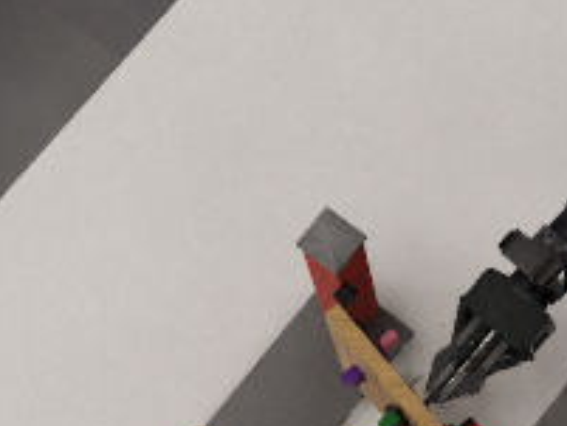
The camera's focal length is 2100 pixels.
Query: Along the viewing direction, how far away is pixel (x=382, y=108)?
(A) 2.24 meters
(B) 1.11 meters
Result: A
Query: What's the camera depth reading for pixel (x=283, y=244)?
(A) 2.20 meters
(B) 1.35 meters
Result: A
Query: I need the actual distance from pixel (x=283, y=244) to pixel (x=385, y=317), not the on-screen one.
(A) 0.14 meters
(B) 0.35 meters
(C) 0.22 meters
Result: A
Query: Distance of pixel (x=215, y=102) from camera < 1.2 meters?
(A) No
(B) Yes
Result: A
